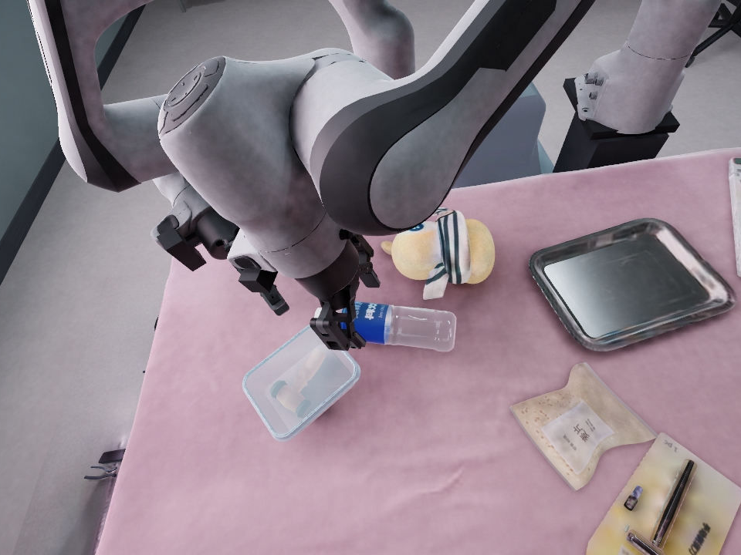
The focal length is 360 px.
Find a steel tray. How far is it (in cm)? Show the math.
Location: (655, 284)
Opposite edges: (552, 308), (703, 256)
Size in the image = √((703 − 552)² + (308 − 256)²) = 160 px
Actual size ≈ 25.9 cm
Depth = focal length × actual size ÷ size in the image = 360 × 25.9 ÷ 160 = 58.3 cm
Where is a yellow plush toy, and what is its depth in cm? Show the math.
Location: (459, 253)
Opposite edges: (407, 276), (487, 228)
Size in the image = √((487 − 407)² + (276 − 228)²) = 93 px
Actual size ≈ 14.6 cm
Depth = focal length × actual size ÷ size in the image = 360 × 14.6 ÷ 93 = 56.5 cm
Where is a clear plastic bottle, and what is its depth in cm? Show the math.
Location: (400, 320)
Opposite edges: (401, 345), (406, 306)
Size in the image = √((406 − 401)² + (345 − 306)²) = 39 px
Actual size ≈ 5.7 cm
Depth = focal length × actual size ÷ size in the image = 360 × 5.7 ÷ 39 = 52.6 cm
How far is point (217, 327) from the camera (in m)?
0.608
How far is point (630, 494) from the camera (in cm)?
43.0
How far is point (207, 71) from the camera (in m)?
0.239
